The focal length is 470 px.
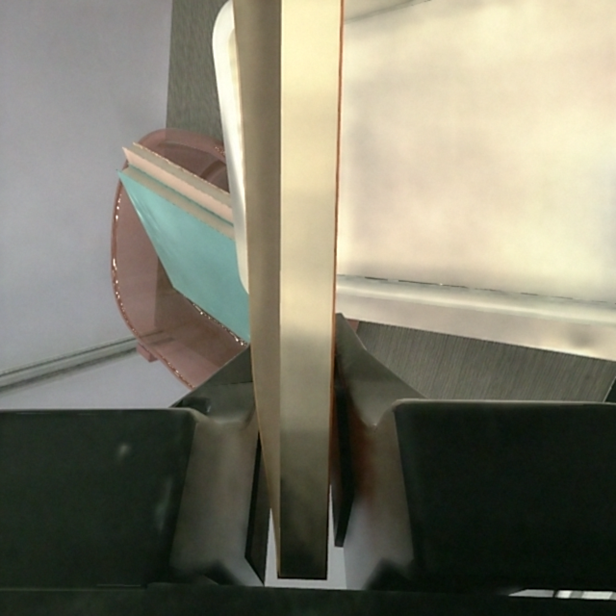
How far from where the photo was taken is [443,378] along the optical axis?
21.83 inches

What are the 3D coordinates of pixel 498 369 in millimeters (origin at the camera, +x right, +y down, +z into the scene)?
(206, 66, 512)

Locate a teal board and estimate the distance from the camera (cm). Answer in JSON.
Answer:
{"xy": [218, 283], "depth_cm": 63.5}

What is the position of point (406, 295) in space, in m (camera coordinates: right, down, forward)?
(0.057, -0.007, 0.273)

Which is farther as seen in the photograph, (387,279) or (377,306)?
(387,279)

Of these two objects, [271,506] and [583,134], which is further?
[583,134]

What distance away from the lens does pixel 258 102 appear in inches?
2.84

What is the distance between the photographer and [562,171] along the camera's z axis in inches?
8.97

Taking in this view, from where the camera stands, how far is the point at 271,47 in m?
0.100

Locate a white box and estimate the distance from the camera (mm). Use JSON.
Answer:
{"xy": [483, 322], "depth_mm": 237}

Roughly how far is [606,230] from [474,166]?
0.235 feet

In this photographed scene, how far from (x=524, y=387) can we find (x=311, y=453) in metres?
0.494

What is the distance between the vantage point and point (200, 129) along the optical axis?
723 millimetres

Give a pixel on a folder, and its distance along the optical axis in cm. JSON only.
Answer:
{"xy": [219, 200], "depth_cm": 52.7}

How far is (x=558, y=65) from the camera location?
21.8cm

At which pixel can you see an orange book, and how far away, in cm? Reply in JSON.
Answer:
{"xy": [299, 421], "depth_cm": 6.4}

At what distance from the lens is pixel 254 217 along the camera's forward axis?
2.55 inches

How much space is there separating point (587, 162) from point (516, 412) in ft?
0.756

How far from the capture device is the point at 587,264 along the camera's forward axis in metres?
0.232

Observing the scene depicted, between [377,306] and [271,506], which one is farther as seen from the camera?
[377,306]

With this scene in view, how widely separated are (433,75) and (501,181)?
6.8 cm
